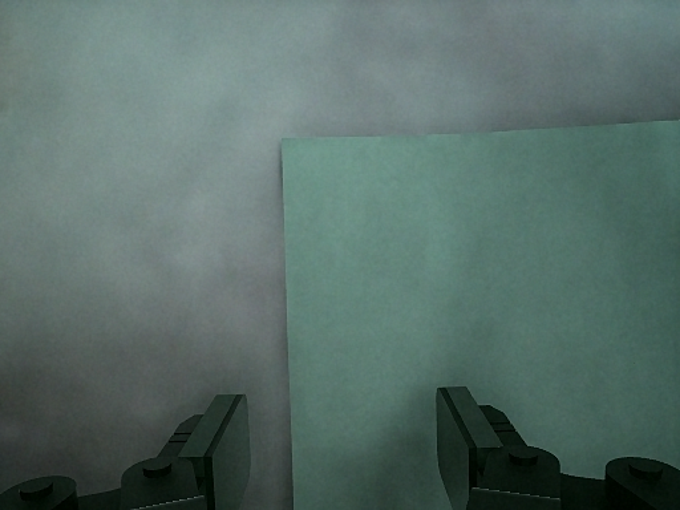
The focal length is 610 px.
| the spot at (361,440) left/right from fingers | Right 0.5cm. |
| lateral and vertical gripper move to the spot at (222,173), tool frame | Left 3.3cm, then up 6.3cm. |
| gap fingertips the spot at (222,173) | 7.7cm. |
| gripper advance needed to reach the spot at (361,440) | 1.2cm. |
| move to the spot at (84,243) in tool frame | Left 7.1cm, then up 4.4cm, then forward 2.5cm. |
